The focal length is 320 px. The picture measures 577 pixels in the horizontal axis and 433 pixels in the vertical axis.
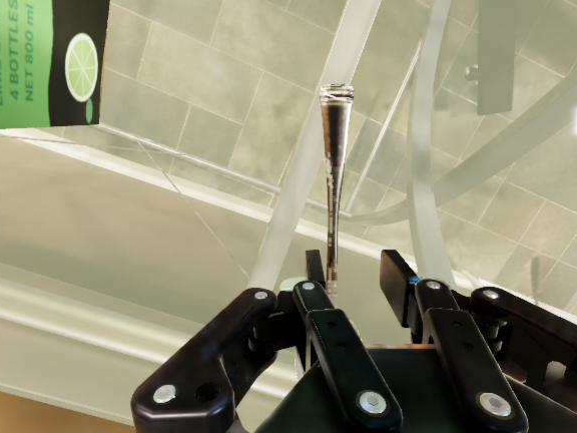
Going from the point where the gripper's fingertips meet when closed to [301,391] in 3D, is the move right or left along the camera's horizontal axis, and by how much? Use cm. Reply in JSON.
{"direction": "left", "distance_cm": 2.9}

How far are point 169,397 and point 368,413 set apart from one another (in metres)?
0.045

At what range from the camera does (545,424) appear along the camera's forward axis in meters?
0.068

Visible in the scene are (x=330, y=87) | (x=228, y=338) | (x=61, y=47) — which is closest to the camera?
(x=228, y=338)

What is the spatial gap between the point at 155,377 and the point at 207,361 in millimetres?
13

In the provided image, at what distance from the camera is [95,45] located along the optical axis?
0.492 ft

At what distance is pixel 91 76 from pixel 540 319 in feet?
0.681

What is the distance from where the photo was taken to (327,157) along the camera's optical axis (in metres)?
0.169

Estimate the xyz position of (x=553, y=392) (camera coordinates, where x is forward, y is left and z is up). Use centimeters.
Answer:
(9.7, -8.2, -5.4)

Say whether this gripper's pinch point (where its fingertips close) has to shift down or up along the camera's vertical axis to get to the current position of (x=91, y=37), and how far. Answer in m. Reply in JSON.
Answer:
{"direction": "up", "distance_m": 0.108}

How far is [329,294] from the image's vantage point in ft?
0.603

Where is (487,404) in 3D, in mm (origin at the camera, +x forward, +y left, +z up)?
(65, -41, -39)

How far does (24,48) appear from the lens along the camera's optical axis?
109 mm

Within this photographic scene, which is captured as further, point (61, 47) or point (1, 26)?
point (61, 47)

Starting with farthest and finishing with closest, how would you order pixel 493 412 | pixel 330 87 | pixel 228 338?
pixel 330 87
pixel 228 338
pixel 493 412

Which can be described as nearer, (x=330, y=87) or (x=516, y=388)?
(x=516, y=388)

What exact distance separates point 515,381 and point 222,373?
0.244 ft

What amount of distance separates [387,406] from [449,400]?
0.76 inches

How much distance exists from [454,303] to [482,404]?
0.047 metres

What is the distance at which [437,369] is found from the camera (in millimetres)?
84

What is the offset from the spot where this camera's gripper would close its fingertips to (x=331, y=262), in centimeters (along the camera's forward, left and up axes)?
(1.1, 0.8, 0.0)

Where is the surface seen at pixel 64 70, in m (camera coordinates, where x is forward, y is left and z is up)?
(0.132, 0.093, 0.061)

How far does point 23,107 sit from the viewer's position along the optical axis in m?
0.114

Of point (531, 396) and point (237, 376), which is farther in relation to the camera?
point (237, 376)

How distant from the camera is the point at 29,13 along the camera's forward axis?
10.8 cm

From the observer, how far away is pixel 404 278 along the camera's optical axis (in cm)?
13.3

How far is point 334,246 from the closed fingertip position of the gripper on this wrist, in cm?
1.5
